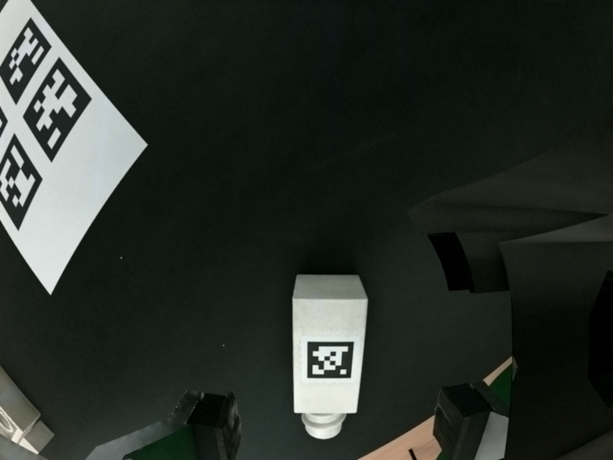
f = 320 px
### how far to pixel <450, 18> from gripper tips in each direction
Right: 2.5 inches, up: 6.3 inches, forward: 2.2 inches

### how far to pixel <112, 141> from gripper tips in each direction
Left: 4.4 inches, up: 3.8 inches, forward: 2.7 inches

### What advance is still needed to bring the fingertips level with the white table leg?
1.9 inches

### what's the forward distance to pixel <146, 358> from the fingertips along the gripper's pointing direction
3.3 inches

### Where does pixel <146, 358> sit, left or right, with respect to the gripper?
Left

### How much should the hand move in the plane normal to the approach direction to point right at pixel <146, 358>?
Left: 4.2 inches, down: 1.2 inches

